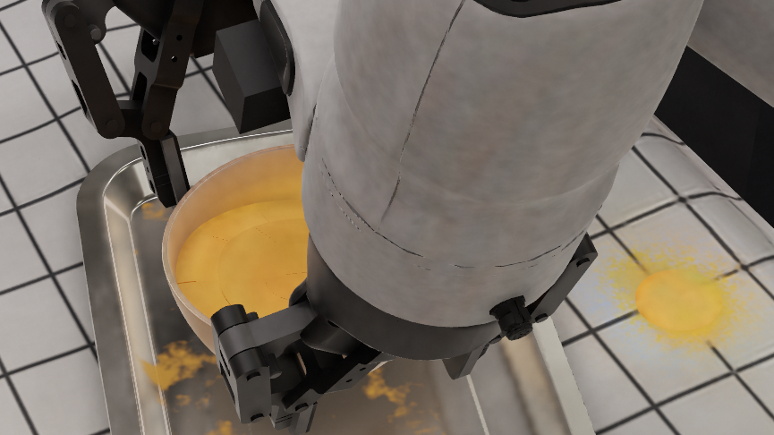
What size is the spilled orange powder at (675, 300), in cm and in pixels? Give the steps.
True span ≈ 3.7 cm
Opposite edges: (635, 300), (721, 300)
Span in pixels = 721 − 635 = 86 px
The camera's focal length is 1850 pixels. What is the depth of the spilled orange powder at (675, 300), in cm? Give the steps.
Depth = focal length × true span ÷ span in pixels = 1850 × 3.7 ÷ 86 = 79.6 cm
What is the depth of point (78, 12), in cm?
73.8
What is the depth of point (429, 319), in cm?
55.2
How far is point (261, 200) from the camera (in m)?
0.797
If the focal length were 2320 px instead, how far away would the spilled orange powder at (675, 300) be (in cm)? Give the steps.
Depth = focal length × true span ÷ span in pixels = 2320 × 3.7 ÷ 86 = 99.8 cm
